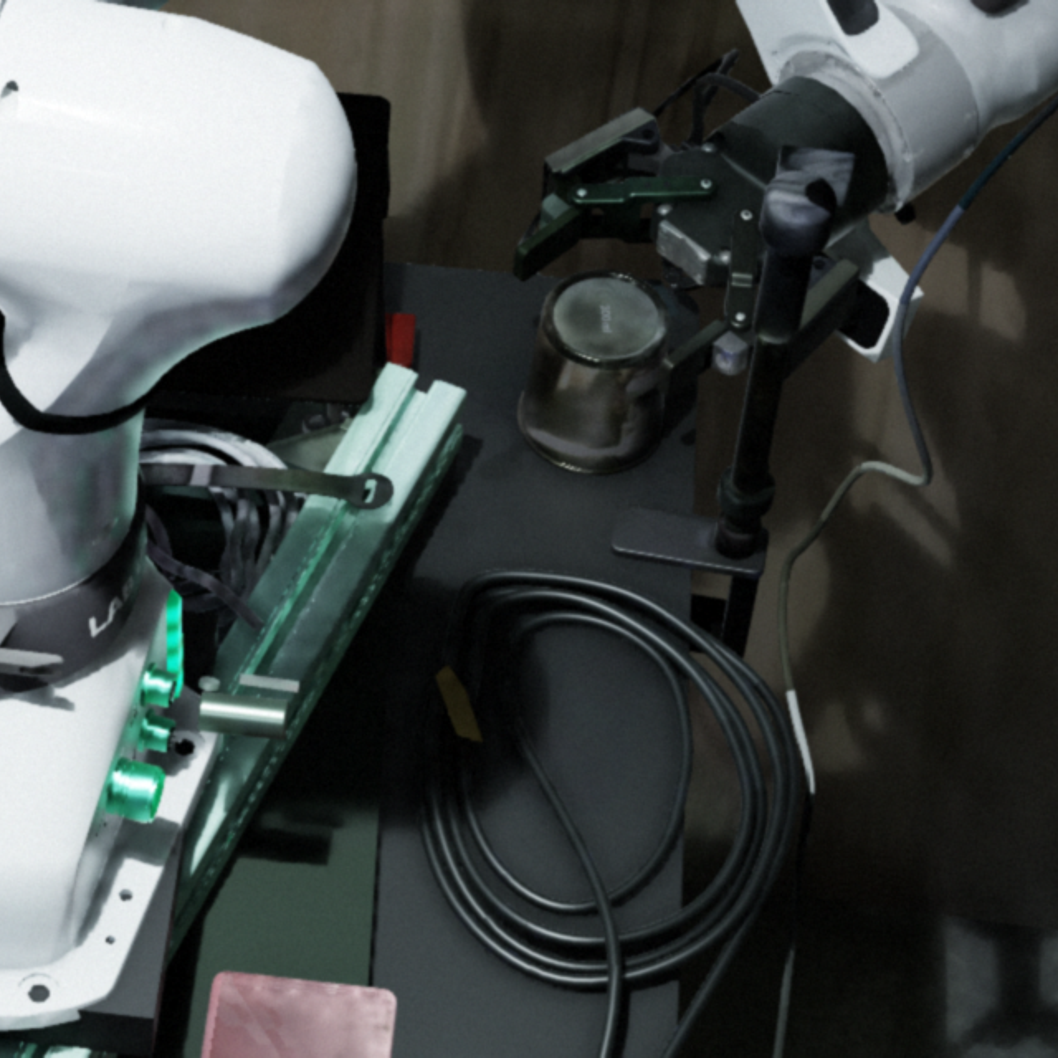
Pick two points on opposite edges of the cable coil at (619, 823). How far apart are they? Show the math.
True span ≈ 16.1 cm
Edges: (415, 767), (779, 868)
Span in pixels = √((779 − 415)² + (868 − 767)²) = 378 px
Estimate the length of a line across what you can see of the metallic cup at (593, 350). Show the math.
True span ≈ 9.4 cm
Edges: (589, 475), (597, 269)
Span in pixels = √((597 − 589)² + (475 − 269)²) = 206 px
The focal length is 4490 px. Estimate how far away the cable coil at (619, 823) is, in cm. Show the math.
Distance = focal length × true span ÷ span in pixels = 4490 × 16.1 ÷ 378 = 191.2 cm
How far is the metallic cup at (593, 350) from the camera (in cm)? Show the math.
Distance = focal length × true span ÷ span in pixels = 4490 × 9.4 ÷ 206 = 204.9 cm
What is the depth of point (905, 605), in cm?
281.7
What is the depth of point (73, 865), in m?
1.73
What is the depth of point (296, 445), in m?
2.01
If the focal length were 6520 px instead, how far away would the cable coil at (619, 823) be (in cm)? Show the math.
Distance = focal length × true span ÷ span in pixels = 6520 × 16.1 ÷ 378 = 277.7 cm
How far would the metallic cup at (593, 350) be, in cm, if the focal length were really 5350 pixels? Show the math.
Distance = focal length × true span ÷ span in pixels = 5350 × 9.4 ÷ 206 = 244.1 cm
